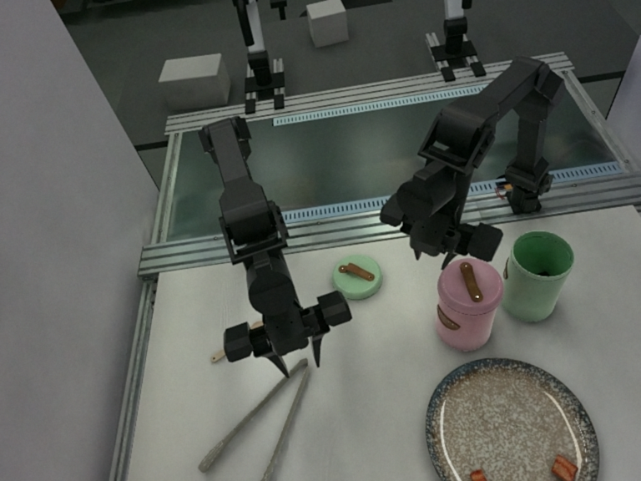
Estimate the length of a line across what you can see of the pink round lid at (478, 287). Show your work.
Actual size ≈ 10.9 cm
Endpoints: (437, 287), (503, 287)
Size in the image = 503 - 437 = 66 px
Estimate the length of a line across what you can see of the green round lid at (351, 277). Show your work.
Actual size ≈ 11.1 cm
Endpoints: (331, 277), (383, 277)
Size in the image = 383 - 331 = 52 px
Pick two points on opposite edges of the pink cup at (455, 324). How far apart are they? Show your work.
Actual size ≈ 10.2 cm
Endpoints: (435, 320), (490, 331)
Size in the image = sqrt((490 - 435)^2 + (331 - 320)^2) = 56 px
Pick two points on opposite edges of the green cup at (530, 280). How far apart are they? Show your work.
Actual size ≈ 18.2 cm
Endpoints: (514, 317), (553, 233)
Size in the image = sqrt((553 - 514)^2 + (317 - 233)^2) = 93 px
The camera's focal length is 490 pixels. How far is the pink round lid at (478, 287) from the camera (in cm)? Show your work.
Distance from the camera = focal length * actual size / size in the image = 490 * 10.9 / 66 = 80.9 cm
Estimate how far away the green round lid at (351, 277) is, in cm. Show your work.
Distance from the camera = focal length * actual size / size in the image = 490 * 11.1 / 52 = 104.6 cm
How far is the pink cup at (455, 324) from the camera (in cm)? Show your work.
Distance from the camera = focal length * actual size / size in the image = 490 * 10.2 / 56 = 89.2 cm
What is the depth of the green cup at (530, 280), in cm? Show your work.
Distance from the camera = focal length * actual size / size in the image = 490 * 18.2 / 93 = 95.9 cm
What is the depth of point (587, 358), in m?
0.907
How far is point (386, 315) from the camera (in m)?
1.018
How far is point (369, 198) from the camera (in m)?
1.223
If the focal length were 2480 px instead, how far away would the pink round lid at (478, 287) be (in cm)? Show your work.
Distance from the camera = focal length * actual size / size in the image = 2480 * 10.9 / 66 = 409.6 cm
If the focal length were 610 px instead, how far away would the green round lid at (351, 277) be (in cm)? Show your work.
Distance from the camera = focal length * actual size / size in the image = 610 * 11.1 / 52 = 130.2 cm
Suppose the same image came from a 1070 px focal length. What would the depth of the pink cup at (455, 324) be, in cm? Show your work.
Distance from the camera = focal length * actual size / size in the image = 1070 * 10.2 / 56 = 194.9 cm
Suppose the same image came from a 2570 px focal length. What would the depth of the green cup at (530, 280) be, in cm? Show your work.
Distance from the camera = focal length * actual size / size in the image = 2570 * 18.2 / 93 = 502.9 cm
